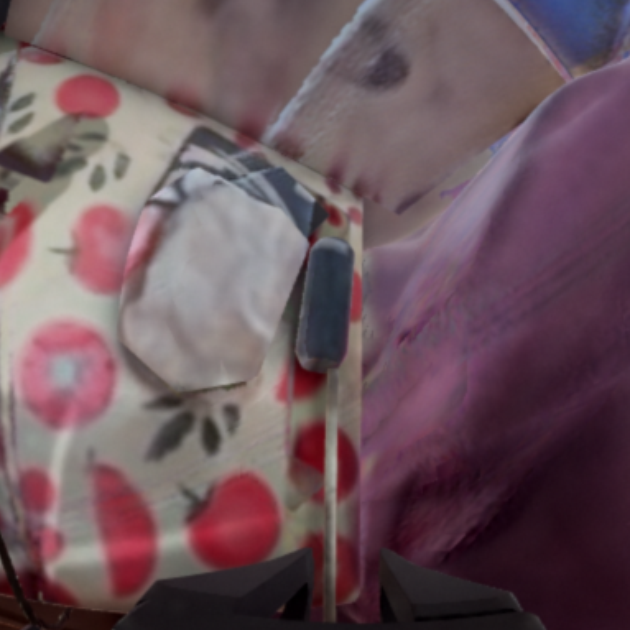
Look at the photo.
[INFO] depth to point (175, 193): 14.9 centimetres
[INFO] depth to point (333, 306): 17.5 centimetres
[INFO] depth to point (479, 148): 21.1 centimetres
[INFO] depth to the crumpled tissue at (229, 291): 14.0 centimetres
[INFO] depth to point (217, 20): 15.3 centimetres
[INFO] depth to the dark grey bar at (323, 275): 18.3 centimetres
